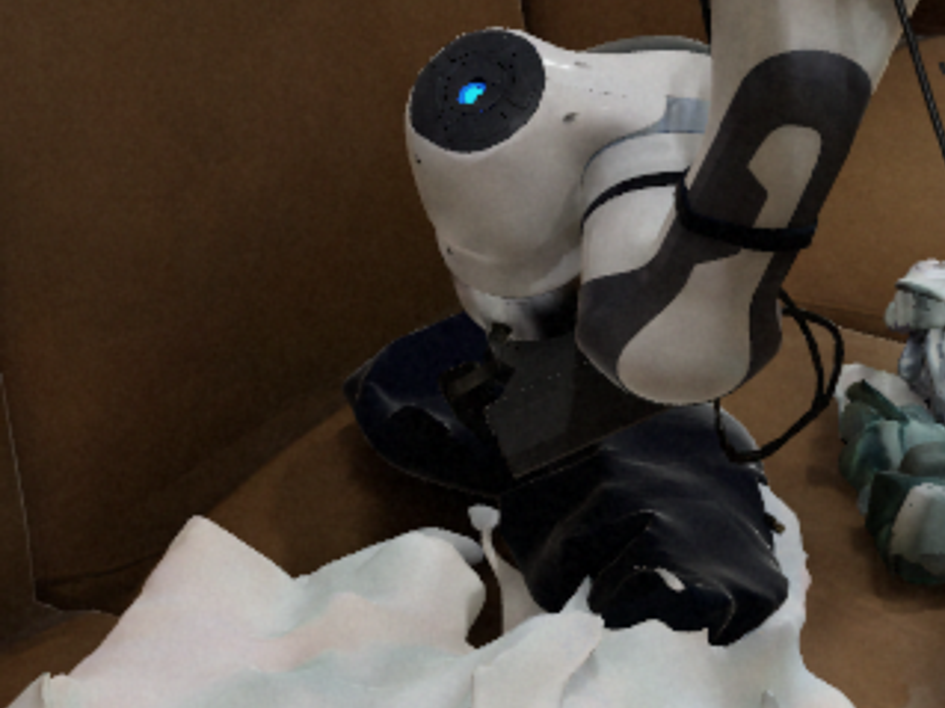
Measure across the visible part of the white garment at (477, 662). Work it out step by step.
Physical size ≈ 40.8 cm
Opposite edges: (26, 689), (799, 644)
Size in the image = √((799 − 26)² + (689 − 644)²) = 774 px
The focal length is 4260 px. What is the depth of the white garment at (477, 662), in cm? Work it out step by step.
Depth = focal length × physical size ÷ size in the image = 4260 × 40.8 ÷ 774 = 224.6 cm
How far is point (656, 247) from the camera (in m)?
2.021
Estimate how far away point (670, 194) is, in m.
2.057
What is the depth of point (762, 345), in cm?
206.4
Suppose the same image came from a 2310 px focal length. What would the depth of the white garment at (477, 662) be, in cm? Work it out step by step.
Depth = focal length × physical size ÷ size in the image = 2310 × 40.8 ÷ 774 = 121.8 cm
